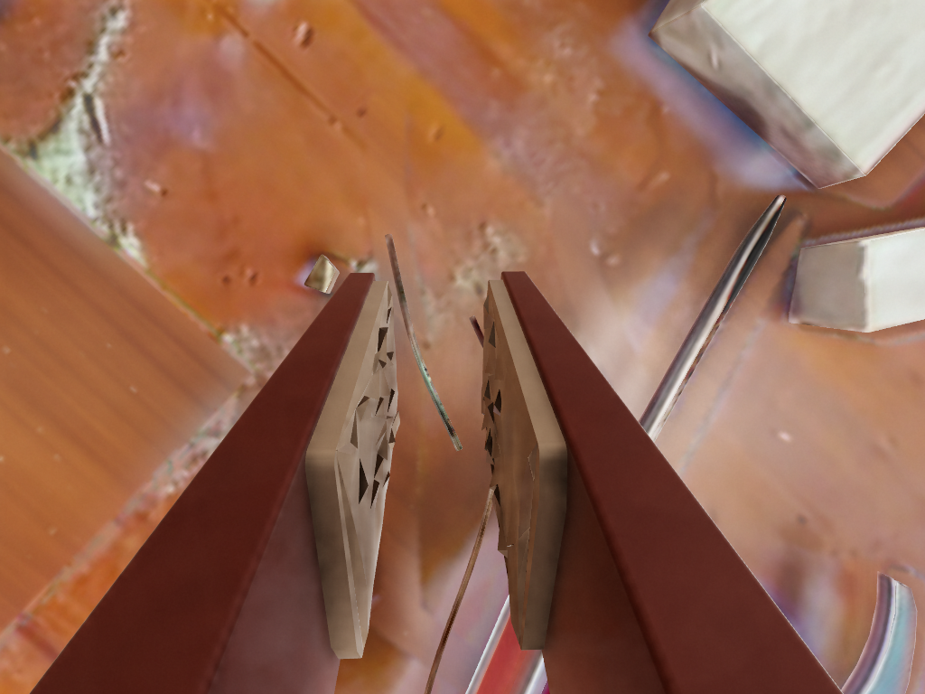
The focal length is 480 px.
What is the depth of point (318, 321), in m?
0.051
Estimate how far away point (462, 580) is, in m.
0.101
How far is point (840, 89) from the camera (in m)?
0.090
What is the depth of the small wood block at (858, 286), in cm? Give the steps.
Actual span: about 1.9 cm
Opposite edges: (850, 239), (866, 332)
Span in pixels = sqrt((866 - 850)^2 + (332 - 239)^2) = 94 px
Distance = focal length * actual span / span in pixels = 480 * 1.9 / 94 = 9.7 cm
